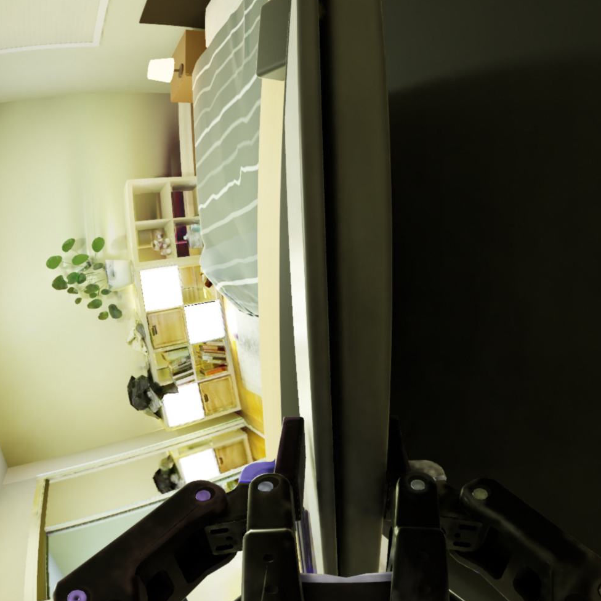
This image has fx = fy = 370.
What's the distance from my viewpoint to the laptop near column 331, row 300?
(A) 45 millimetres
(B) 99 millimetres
B
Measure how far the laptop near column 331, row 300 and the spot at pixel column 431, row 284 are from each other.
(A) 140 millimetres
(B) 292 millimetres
A
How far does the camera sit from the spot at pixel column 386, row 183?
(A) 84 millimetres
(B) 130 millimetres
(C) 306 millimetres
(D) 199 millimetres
A
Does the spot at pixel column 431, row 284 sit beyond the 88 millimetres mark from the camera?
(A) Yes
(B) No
A
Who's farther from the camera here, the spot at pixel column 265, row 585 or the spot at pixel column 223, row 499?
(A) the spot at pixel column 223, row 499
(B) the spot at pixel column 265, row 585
A
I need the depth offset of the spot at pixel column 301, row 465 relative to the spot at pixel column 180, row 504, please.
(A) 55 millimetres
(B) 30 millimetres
B
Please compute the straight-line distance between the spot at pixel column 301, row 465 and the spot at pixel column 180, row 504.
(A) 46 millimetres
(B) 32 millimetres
A
